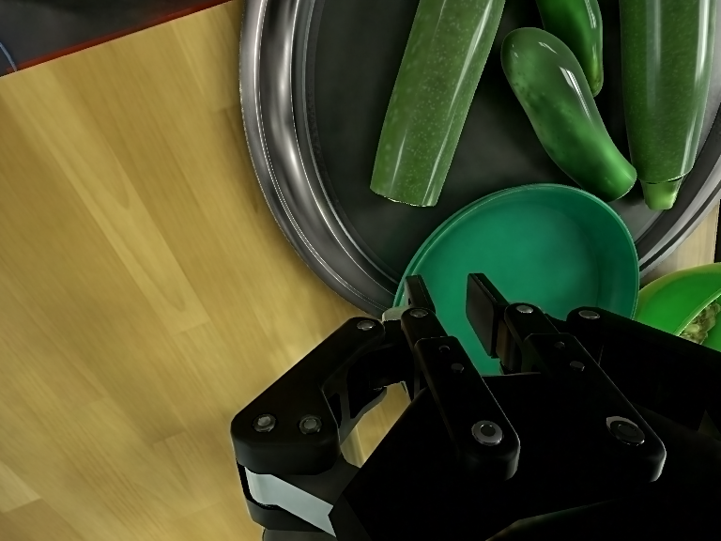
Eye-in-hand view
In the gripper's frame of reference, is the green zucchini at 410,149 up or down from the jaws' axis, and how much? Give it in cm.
up: 6.2

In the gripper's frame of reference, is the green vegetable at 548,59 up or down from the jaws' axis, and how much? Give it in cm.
up: 10.5

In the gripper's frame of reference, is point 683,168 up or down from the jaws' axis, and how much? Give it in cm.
up: 4.9

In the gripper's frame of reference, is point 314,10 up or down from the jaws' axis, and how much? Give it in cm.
up: 12.9

